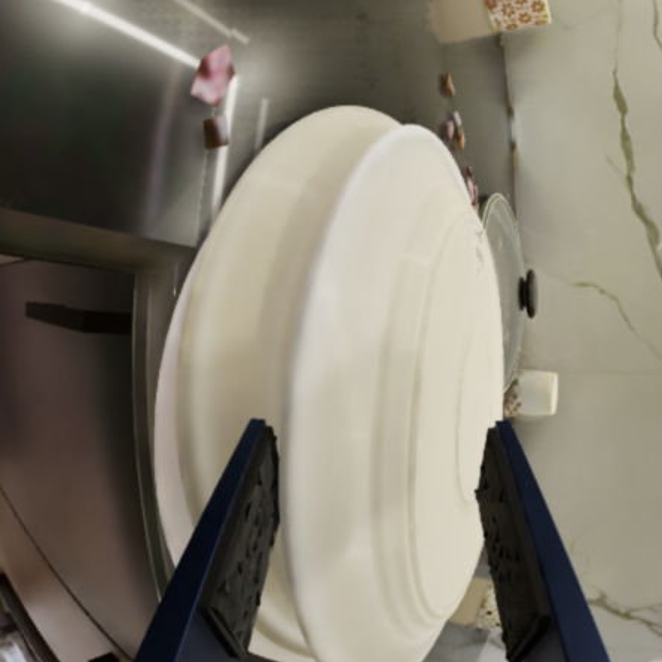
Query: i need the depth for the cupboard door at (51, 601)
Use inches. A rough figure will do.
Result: 15 in
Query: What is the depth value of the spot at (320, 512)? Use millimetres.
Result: 105 mm
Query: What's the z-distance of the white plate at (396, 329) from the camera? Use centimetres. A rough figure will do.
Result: 13 cm
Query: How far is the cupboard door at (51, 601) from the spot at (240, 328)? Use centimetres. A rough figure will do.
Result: 53 cm
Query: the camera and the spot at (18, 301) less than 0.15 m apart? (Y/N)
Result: N
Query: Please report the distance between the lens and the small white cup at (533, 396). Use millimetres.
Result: 494 mm
